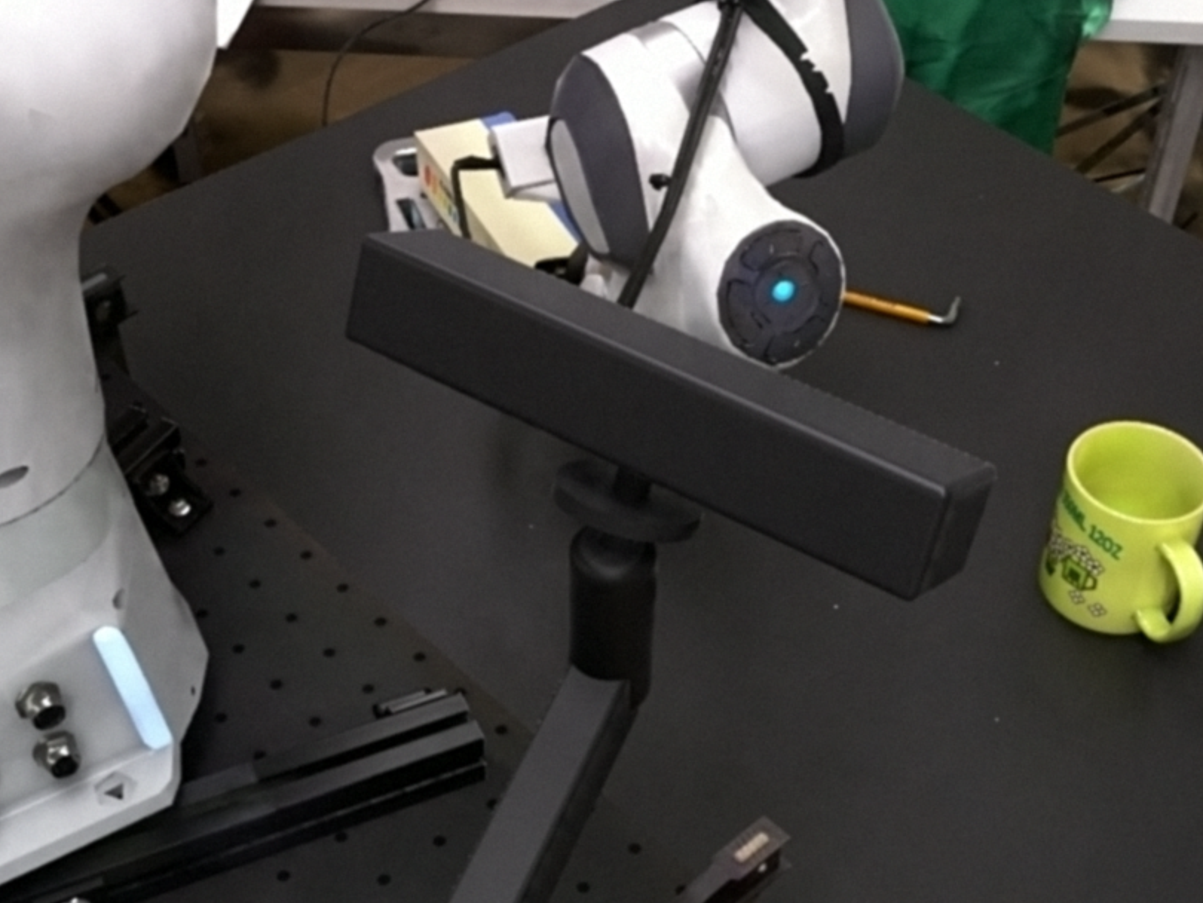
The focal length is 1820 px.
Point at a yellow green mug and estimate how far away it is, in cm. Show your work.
Position in the image: (1135, 499)
Edges: (1114, 633), (1152, 425)
Apparent size = √((1152 − 1114)² + (633 − 425)²) = 211 px
Real size ≈ 12.5 cm
Distance = focal length × real size ÷ apparent size = 1820 × 12.5 ÷ 211 = 107.8 cm
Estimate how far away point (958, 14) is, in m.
1.595
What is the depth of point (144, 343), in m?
1.206
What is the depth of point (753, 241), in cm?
85.8
